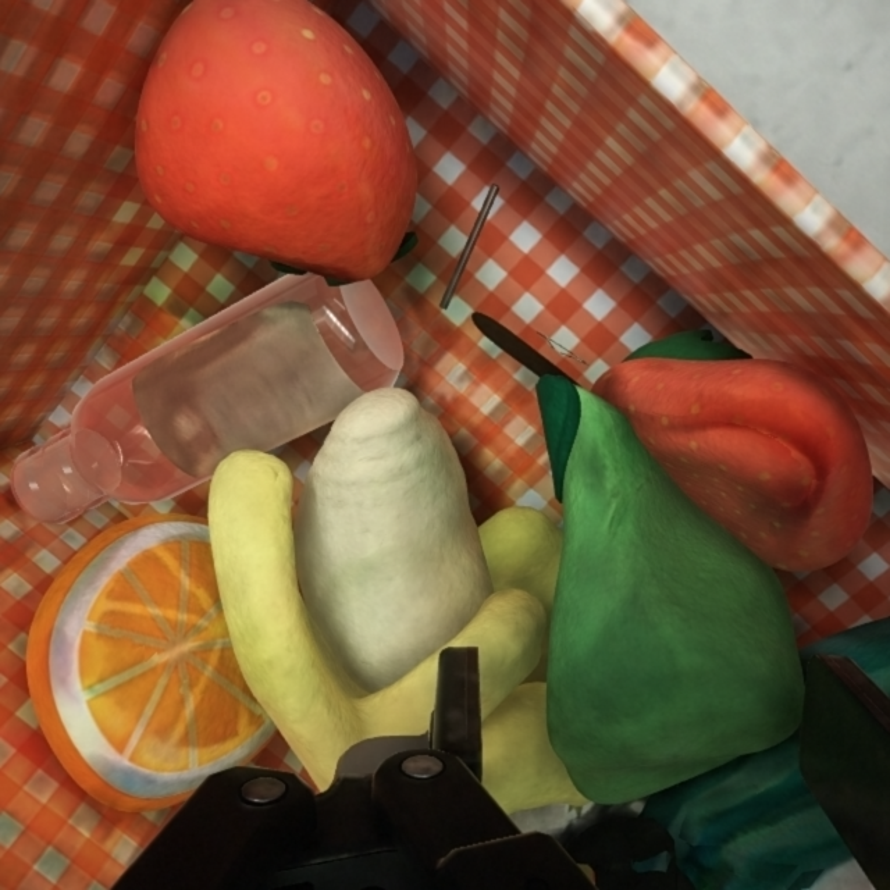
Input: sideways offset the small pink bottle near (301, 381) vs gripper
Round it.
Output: 6 cm left
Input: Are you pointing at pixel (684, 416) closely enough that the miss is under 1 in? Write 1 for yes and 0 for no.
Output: 0
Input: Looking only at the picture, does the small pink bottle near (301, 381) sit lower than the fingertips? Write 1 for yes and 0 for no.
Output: 0
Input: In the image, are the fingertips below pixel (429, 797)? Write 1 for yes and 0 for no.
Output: 0
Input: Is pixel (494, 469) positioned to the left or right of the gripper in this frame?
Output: left
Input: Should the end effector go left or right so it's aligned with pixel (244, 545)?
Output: left
